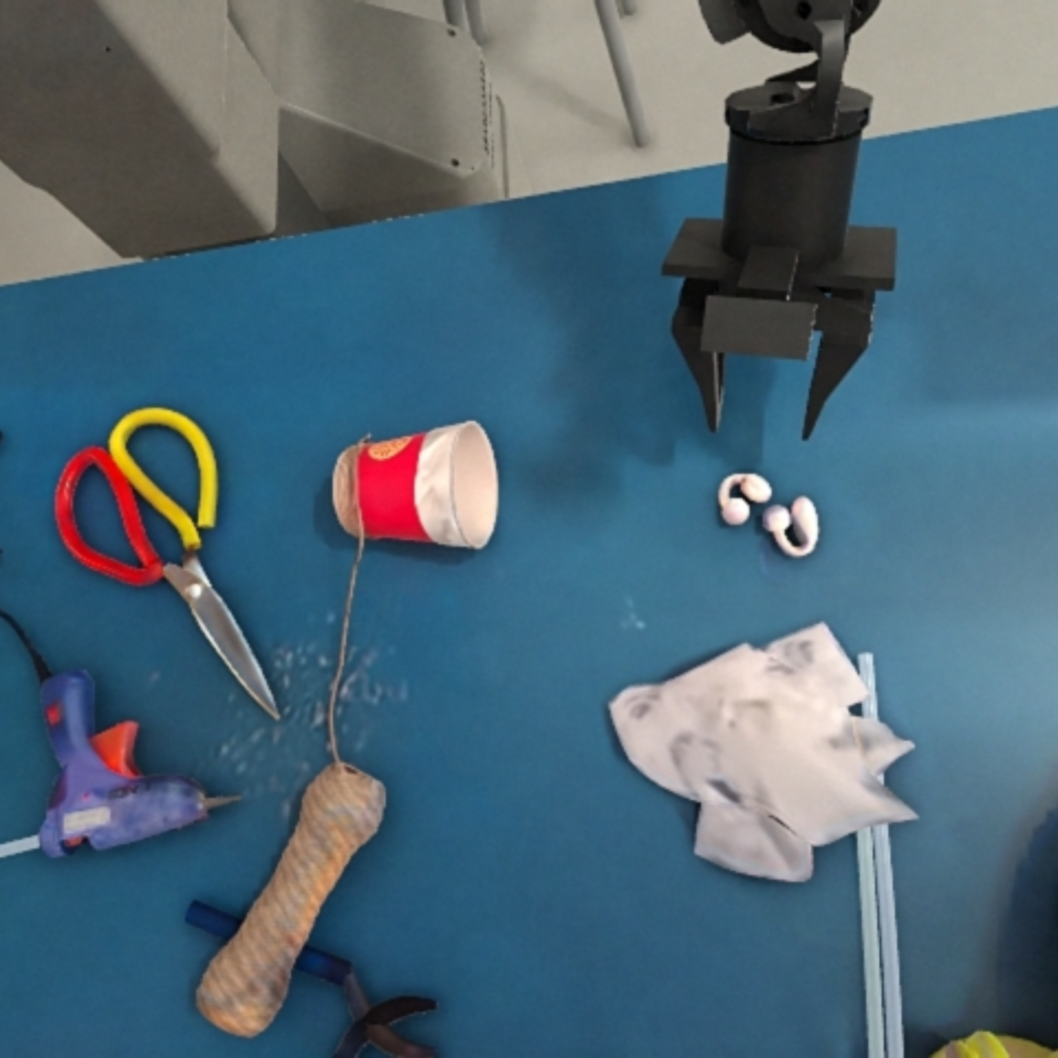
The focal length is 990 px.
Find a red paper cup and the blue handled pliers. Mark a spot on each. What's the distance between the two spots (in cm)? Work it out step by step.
Red paper cup: pixel (415, 470), depth: about 55.1 cm
Blue handled pliers: pixel (395, 1008), depth: about 53.3 cm
Gap across the image: about 29.1 cm
Depth gap = 55.1 - 53.3 = 1.8 cm
Distance = sqrt(gap across the image^2 + depth gap^2) = sqrt(29.1^2 + 1.8^2) = 29.2 cm
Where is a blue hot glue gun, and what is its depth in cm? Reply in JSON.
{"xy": [106, 779], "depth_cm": 59.2}
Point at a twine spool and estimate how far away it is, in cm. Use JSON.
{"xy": [272, 940], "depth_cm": 52.2}
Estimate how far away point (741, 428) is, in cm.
58.3
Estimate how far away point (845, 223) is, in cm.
44.6
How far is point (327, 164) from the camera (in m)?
1.129
